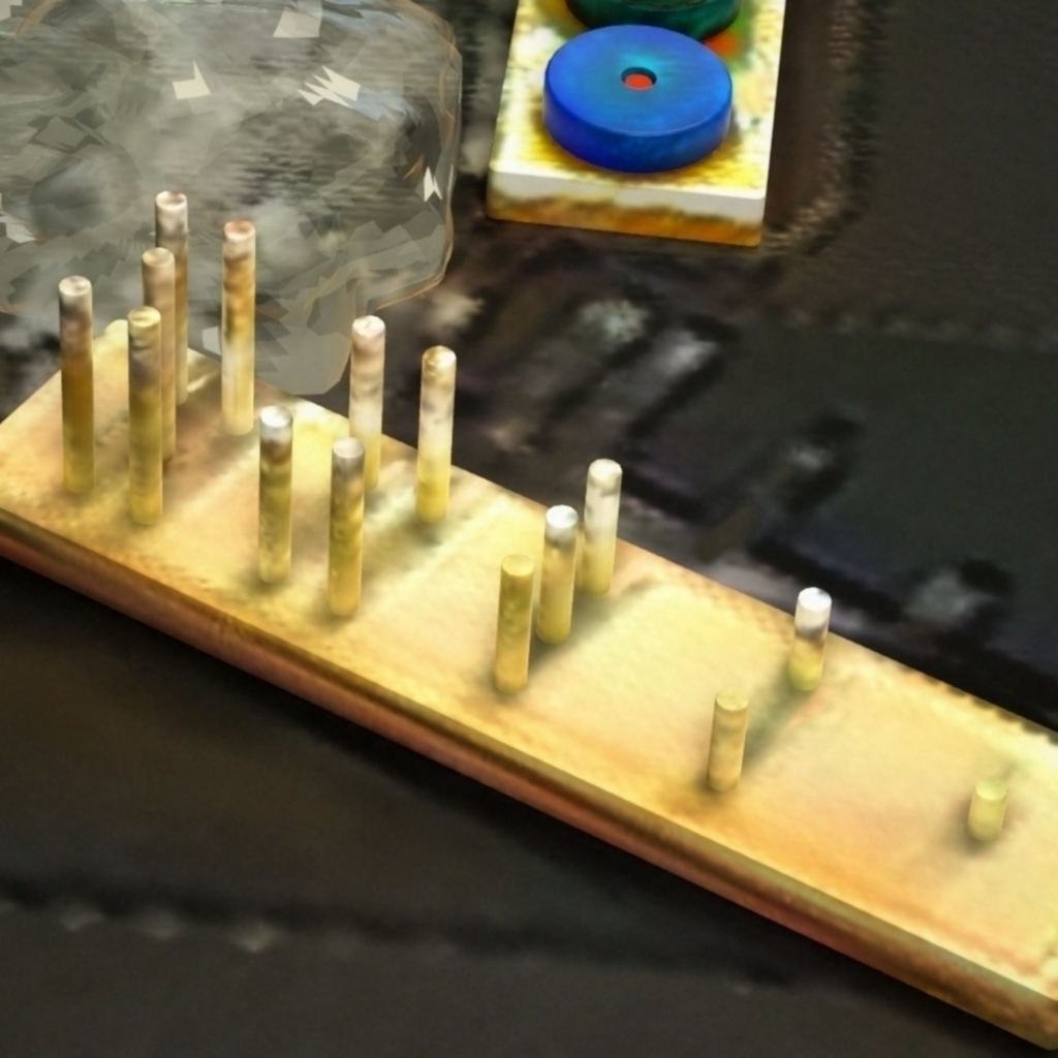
Q: From where this photo was taken, how far away is the blue disc near (653, 114)? Use a full sentence.
A: Judging by eye, the blue disc near (653, 114) is 797 millimeters from the camera.
Q: If I drew a straight line from the wooden pegboard near (300, 492) to the blue disc near (653, 114), how long would it be? Use a full sentence.
A: The 3D distance between the wooden pegboard near (300, 492) and the blue disc near (653, 114) comes to 118 millimeters.
Q: Before I do anything, I need to know how wide the blue disc near (653, 114) is. Use a full sentence.
A: The blue disc near (653, 114) measures 36 millimeters across.
